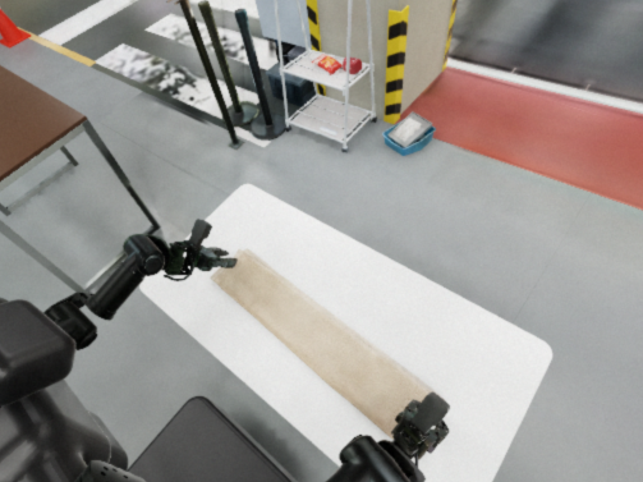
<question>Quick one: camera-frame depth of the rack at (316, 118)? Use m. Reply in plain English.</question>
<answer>2.91 metres.</answer>
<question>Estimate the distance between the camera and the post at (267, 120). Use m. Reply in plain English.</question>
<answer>Roughly 2.95 metres.</answer>
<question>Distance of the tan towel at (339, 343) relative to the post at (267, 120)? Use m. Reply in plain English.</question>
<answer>Roughly 2.24 metres.</answer>
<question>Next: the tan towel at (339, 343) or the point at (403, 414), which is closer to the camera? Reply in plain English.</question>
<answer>Pretty sure it's the point at (403, 414).</answer>
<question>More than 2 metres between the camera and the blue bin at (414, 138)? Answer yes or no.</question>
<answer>Yes</answer>
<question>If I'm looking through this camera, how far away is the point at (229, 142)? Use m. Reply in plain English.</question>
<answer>Somewhere near 3.00 metres.</answer>
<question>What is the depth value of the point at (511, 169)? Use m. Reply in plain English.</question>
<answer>I'd estimate 2.52 metres.</answer>
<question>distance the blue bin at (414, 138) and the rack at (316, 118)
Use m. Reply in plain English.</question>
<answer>Best guess: 0.75 metres.</answer>
